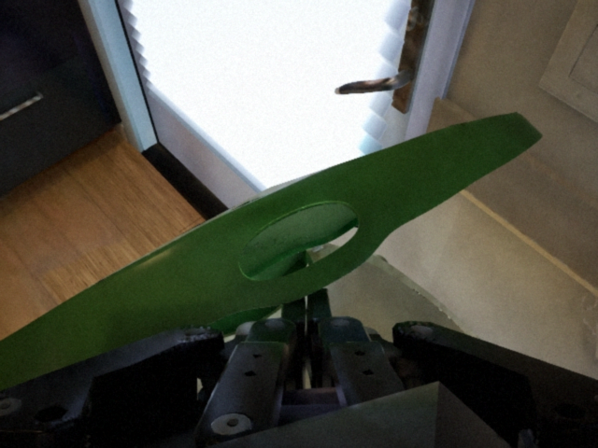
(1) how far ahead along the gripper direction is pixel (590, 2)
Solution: about 310 millimeters
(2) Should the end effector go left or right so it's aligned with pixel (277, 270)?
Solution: left
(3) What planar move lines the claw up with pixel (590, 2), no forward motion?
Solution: right: 240 millimeters, up: 168 millimeters
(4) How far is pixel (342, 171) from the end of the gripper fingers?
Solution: about 52 millimeters
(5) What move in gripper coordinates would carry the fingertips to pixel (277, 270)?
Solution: left: 16 millimeters, down: 31 millimeters, forward: 196 millimeters
